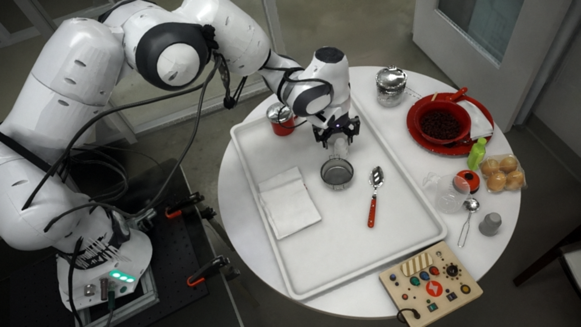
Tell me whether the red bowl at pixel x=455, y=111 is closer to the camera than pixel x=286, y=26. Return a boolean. True
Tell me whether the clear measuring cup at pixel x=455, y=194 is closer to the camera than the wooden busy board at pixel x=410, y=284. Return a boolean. False
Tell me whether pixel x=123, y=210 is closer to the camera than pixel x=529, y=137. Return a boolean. True
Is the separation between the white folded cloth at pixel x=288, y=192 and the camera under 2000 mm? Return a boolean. True
